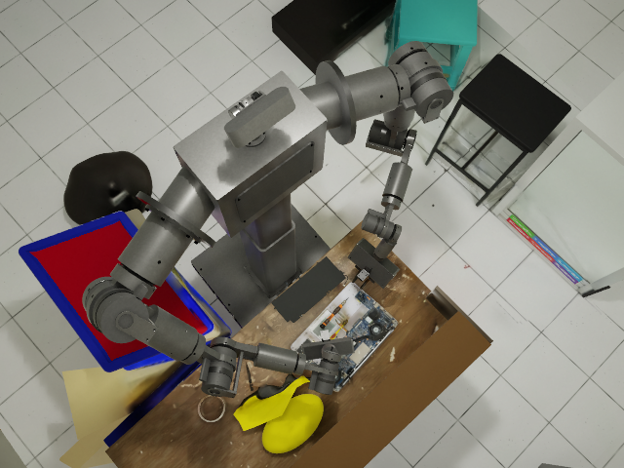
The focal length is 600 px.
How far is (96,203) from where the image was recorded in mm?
2961

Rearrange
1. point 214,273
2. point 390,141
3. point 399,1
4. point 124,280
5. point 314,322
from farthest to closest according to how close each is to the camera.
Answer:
point 399,1 > point 214,273 > point 314,322 > point 390,141 > point 124,280

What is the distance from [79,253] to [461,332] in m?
1.37

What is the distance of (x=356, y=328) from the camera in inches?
86.77

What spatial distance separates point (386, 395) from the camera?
1.98 m

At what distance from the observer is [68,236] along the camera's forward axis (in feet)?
7.12

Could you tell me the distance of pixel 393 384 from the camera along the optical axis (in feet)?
6.54

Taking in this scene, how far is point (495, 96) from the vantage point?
107.22 inches

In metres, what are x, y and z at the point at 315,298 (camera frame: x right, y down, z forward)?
(0.013, 0.240, 2.239)

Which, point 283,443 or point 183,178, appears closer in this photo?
point 183,178

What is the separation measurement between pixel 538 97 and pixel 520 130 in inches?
7.51

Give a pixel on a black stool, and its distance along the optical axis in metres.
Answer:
[501,106], 2.708 metres

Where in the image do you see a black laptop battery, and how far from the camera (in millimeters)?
[312,289], 2250 millimeters

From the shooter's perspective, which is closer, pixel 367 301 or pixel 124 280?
pixel 124 280

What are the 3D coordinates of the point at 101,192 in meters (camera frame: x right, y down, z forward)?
(-1.036, -0.204, 2.980)

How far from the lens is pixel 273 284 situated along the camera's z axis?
248.9cm

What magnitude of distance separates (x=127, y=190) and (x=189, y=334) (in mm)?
1629

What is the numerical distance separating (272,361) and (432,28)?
1950 millimetres

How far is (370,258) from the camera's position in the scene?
2.03 m
